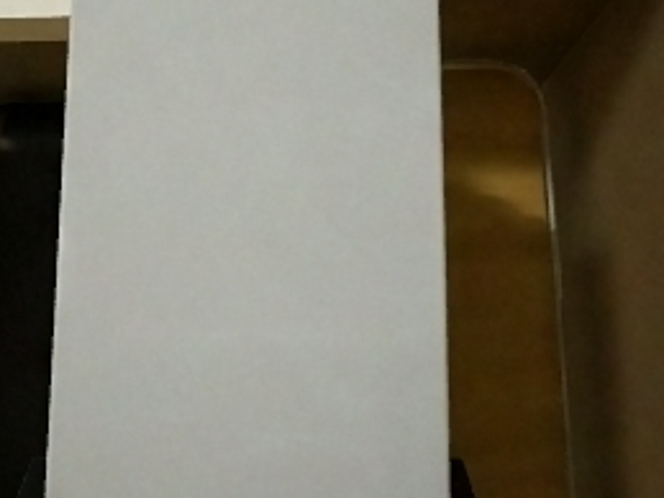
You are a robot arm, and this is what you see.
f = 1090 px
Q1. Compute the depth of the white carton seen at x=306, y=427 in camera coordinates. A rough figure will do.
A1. Roughly 0.15 metres.

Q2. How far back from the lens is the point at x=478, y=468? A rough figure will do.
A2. Roughly 0.24 metres.

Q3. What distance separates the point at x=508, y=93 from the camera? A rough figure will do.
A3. Roughly 0.25 metres.

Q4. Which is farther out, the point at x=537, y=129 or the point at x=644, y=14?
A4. The point at x=537, y=129.

